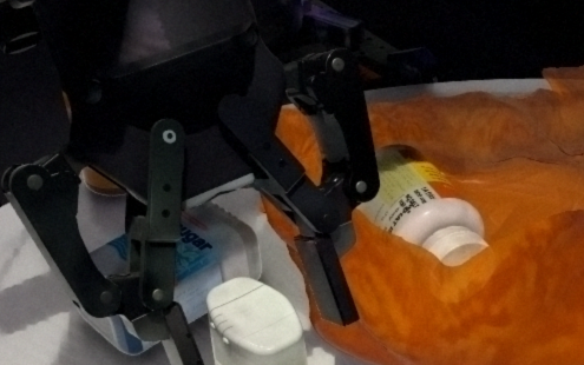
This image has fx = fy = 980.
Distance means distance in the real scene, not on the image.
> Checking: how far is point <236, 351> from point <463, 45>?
Around 30.7 inches, point to point.
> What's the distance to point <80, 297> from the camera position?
Close to 13.3 inches.
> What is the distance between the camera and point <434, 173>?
That's 21.6 inches.
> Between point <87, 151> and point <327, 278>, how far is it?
I'd say 4.1 inches.
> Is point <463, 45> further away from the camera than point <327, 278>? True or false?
True.
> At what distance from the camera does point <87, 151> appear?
The depth is 13.5 inches.
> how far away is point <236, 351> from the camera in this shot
14.1 inches.
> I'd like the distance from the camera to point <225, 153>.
The camera is 14.2 inches from point <225, 153>.
